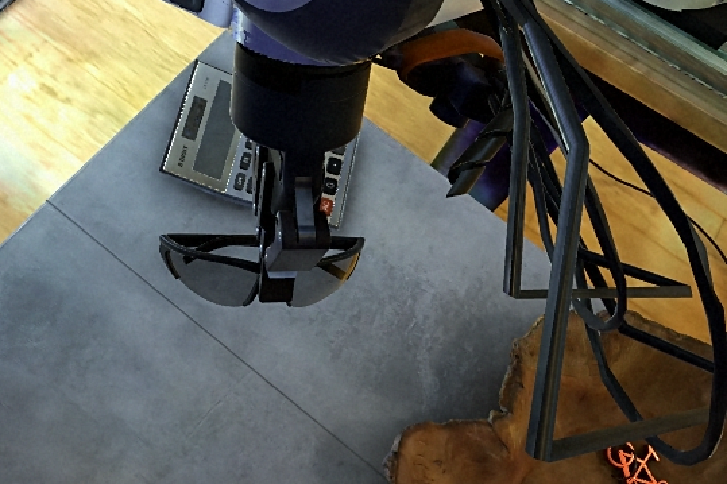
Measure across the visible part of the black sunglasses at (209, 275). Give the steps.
Real size: about 4.4 cm
Edges: (209, 300), (210, 234)
Size in the image = sqrt((210 - 209)^2 + (300 - 234)^2) = 66 px
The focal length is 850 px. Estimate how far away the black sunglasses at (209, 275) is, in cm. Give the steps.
Depth = focal length * real size / size in the image = 850 * 4.4 / 66 = 56.7 cm
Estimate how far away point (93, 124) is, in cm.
149.3
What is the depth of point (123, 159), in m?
0.655
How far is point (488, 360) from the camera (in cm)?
63.5
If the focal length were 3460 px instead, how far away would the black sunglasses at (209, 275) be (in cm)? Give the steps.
Depth = focal length * real size / size in the image = 3460 * 4.4 / 66 = 230.7 cm
